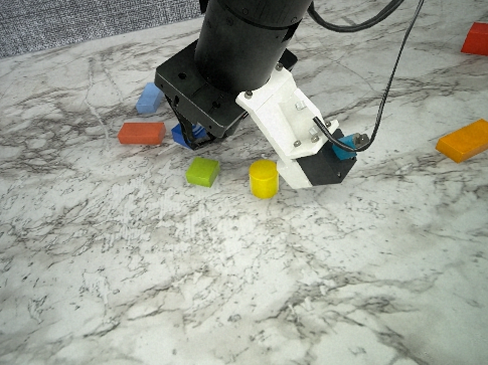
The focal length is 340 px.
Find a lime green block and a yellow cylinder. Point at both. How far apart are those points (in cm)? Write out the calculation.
Lime green block: at (202, 166), depth ≈ 38.9 cm
Yellow cylinder: at (267, 189), depth ≈ 34.9 cm
Difference in the image plane ≈ 7.1 cm
Depth difference = 38.9 − 34.9 = 4.0 cm
Straight-line distance = √(difference in the image plane² + depth difference²) = √(7.1² + 4.0²) = 8.1 cm
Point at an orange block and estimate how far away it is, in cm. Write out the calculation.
Location: (449, 144)
Edge pixels: (464, 126), (477, 154)
Apparent size = √((477 − 464)² + (154 − 126)²) = 31 px
Actual size ≈ 3.3 cm
Depth = focal length × actual size ÷ apparent size = 340 × 3.3 ÷ 31 = 36.2 cm
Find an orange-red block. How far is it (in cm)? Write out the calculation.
Location: (127, 133)
Edge pixels: (117, 133), (164, 133)
Apparent size = 164 − 117 = 47 px
Actual size ≈ 6.4 cm
Depth = focal length × actual size ÷ apparent size = 340 × 6.4 ÷ 47 = 46.3 cm
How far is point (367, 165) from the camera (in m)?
0.367
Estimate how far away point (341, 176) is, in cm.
23.9
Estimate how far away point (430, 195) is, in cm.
32.9
